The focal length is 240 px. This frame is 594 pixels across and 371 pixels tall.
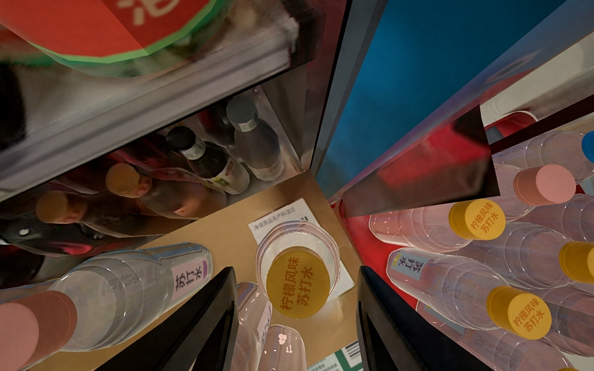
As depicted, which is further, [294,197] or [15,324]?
[294,197]

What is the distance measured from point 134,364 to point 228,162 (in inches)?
11.89

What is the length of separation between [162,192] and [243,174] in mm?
160

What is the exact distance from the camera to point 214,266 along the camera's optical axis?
0.30 metres

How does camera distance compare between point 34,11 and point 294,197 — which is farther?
point 294,197

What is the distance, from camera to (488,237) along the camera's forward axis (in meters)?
0.17

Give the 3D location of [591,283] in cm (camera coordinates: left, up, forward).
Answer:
(-21.3, -7.1, 17.5)

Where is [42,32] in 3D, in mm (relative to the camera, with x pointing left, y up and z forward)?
(94, 57, 90)

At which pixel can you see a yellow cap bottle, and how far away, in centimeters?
(439,286), 22.0 centimeters

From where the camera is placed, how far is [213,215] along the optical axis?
313 mm

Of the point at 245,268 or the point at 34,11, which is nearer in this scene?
the point at 34,11

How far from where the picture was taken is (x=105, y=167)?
1.104 ft

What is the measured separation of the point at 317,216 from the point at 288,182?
0.191ft

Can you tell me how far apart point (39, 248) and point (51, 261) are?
10.0 cm

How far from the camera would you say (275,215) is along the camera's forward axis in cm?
31.3

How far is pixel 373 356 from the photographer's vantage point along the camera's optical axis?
7.8cm

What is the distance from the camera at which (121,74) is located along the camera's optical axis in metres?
0.11

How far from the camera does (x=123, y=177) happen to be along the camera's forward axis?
237 millimetres
